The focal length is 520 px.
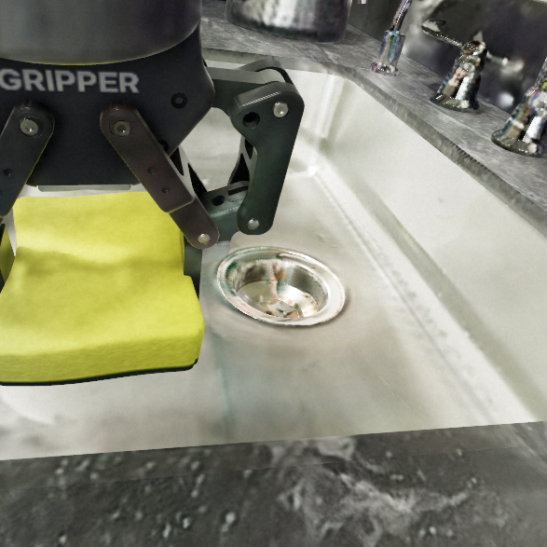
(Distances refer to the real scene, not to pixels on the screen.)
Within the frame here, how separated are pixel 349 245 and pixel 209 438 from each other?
0.900ft

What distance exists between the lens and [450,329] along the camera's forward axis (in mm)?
406

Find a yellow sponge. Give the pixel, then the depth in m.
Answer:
(102, 261), 0.206 m

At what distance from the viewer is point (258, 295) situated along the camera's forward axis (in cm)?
49.8

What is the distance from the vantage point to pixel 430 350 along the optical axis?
410 mm

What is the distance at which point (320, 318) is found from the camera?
435 mm

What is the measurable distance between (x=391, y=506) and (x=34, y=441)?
0.730 feet

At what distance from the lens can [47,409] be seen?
30.5cm

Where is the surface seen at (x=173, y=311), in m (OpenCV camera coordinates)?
(-0.038, 0.014, 0.194)

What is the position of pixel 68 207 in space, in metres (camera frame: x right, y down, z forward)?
(-0.093, -0.030, 0.228)

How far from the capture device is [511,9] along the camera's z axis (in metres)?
0.522

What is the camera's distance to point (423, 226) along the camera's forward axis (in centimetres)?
44.5

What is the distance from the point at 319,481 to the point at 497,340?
0.260 meters

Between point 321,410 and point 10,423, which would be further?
point 321,410

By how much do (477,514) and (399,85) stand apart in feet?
1.621

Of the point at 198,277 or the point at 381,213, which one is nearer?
the point at 198,277

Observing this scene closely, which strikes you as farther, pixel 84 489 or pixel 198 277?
pixel 198 277

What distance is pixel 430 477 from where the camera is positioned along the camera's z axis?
150 millimetres
